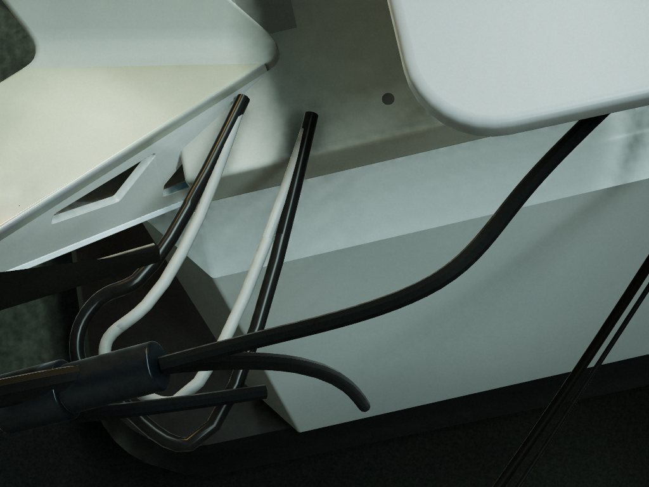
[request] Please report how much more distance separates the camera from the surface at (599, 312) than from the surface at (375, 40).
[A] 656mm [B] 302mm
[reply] [B] 302mm
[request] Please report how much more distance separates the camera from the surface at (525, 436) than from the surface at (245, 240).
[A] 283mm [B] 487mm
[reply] [B] 487mm
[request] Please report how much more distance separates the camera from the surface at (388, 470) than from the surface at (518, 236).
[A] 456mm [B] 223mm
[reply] [A] 456mm
